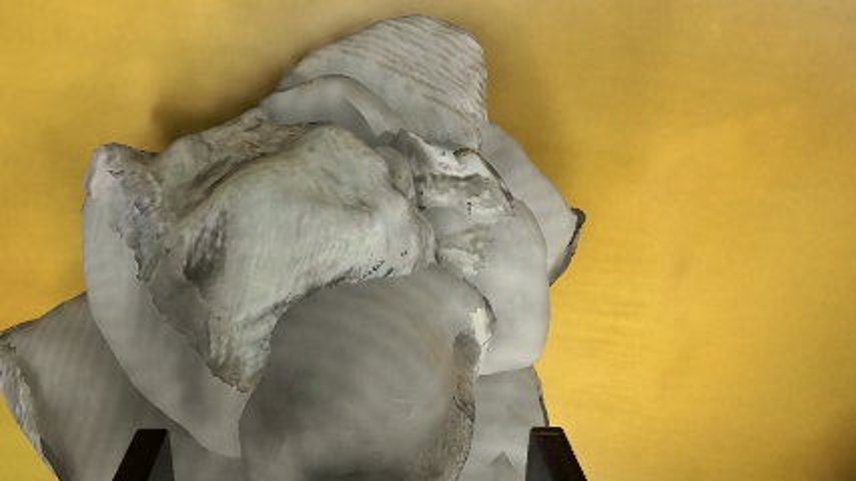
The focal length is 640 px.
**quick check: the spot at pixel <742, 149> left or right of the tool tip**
right

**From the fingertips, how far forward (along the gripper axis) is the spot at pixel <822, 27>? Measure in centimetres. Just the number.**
11.9

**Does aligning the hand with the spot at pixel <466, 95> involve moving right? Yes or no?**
Yes

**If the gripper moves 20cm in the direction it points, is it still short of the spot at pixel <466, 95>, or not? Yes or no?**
No

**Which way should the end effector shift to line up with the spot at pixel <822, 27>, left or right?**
right

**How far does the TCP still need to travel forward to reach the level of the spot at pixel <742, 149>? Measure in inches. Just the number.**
4.7

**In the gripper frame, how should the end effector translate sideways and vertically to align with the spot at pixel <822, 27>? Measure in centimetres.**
18.4 to the right and 8.9 up

